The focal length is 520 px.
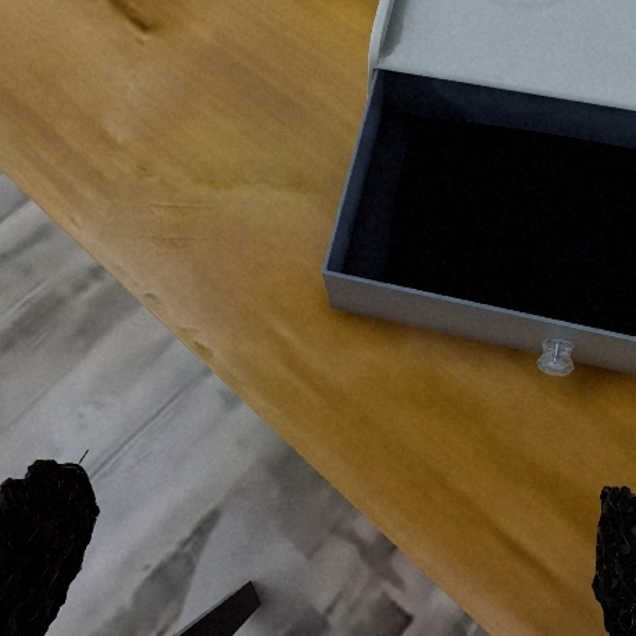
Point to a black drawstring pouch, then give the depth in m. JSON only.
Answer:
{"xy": [506, 217], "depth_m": 0.254}

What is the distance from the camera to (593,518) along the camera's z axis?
0.25m

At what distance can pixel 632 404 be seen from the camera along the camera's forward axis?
0.27 metres

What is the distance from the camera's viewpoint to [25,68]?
1.212 ft

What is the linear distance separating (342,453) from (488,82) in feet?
0.67

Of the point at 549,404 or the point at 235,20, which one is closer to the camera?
the point at 549,404

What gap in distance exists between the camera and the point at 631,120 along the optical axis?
0.27 metres

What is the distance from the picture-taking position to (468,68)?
0.828ft

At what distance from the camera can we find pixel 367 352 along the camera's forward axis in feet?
0.94

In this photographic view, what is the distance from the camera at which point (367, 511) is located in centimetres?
26.0

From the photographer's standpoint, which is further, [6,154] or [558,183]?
[6,154]

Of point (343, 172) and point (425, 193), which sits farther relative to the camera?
point (343, 172)

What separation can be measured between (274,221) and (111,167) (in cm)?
11.3

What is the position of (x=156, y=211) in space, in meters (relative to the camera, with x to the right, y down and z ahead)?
(-0.098, -0.066, 0.325)

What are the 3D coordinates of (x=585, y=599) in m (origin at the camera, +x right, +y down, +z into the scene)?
(0.126, 0.132, 0.239)

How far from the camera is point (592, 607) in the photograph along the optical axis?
0.24 meters

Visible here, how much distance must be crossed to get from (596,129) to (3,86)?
1.266 feet

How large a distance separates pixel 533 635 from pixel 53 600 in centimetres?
22.7
